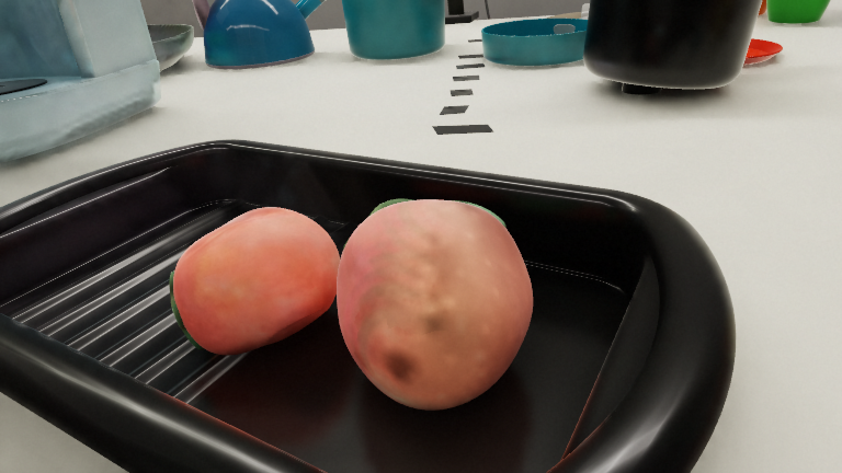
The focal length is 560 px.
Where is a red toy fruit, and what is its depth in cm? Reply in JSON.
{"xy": [247, 289], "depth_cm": 15.0}
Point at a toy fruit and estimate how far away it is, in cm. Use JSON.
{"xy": [425, 263], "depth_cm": 12.8}
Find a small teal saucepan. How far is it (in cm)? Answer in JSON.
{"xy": [508, 42], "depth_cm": 51.0}
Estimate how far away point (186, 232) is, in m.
0.249
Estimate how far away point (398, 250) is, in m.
0.132
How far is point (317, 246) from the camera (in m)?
0.166
